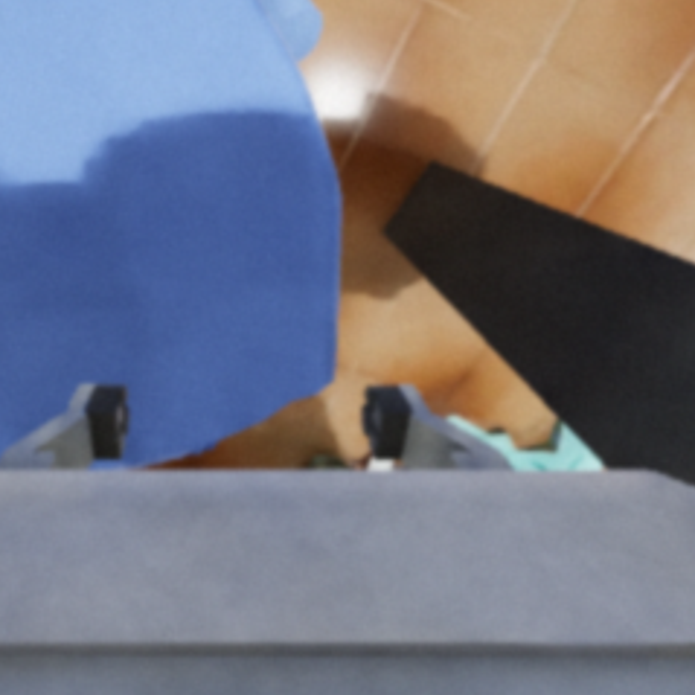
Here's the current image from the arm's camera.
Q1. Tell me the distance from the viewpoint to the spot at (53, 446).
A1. 11.7 cm

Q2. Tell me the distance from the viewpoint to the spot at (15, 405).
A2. 26.2 cm

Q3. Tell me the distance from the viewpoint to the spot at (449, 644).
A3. 8.9 cm

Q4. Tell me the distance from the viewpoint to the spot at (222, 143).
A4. 21.9 cm

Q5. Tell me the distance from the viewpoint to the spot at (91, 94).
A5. 18.7 cm

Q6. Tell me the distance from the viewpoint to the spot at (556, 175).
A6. 90.2 cm

